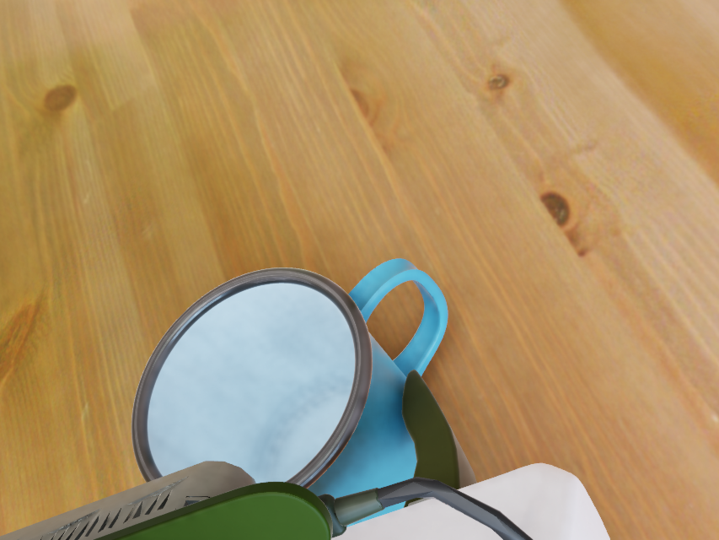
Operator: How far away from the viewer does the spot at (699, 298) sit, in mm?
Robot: 372mm
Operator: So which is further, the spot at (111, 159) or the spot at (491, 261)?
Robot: the spot at (111, 159)
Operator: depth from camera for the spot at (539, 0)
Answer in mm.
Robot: 484mm
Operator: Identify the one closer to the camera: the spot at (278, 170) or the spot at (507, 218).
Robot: the spot at (507, 218)
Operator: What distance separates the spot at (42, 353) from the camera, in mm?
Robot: 510mm
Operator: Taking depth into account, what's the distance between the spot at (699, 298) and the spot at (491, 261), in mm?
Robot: 85mm
